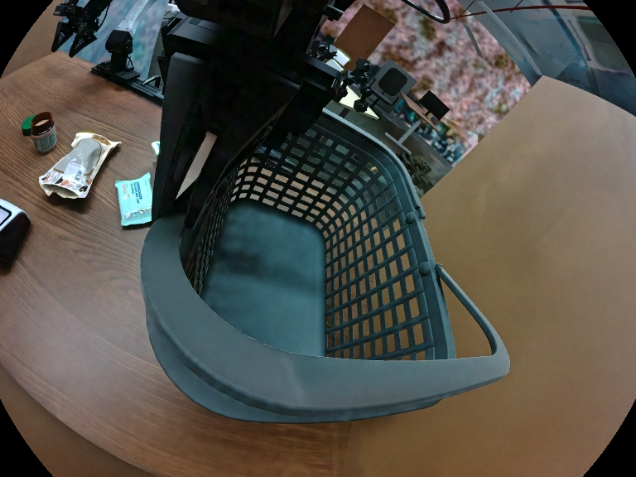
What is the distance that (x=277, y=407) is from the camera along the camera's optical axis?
0.058m

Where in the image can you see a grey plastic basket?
(246,361)

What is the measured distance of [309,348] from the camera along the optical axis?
0.411 meters

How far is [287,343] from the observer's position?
396 millimetres

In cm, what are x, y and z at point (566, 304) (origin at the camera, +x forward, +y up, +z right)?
(17.9, -8.0, 30.1)

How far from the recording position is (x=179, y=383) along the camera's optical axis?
0.328 feet

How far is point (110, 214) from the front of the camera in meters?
0.353

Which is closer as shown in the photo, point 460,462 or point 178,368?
point 178,368

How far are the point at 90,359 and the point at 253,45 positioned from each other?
431mm

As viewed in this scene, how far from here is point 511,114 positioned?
0.413 meters

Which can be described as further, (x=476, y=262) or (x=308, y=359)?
(x=476, y=262)

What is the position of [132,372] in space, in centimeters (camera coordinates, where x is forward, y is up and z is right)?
(25.3, -19.9, -27.7)

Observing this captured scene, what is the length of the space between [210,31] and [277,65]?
0.122ft

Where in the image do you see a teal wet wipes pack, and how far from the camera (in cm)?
(140, 195), 38.5 cm

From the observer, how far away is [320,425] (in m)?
0.357

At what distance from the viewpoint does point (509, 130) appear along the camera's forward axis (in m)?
0.404

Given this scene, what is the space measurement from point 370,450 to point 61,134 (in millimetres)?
968

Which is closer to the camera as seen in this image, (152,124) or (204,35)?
(204,35)

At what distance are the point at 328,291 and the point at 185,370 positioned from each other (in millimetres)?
452
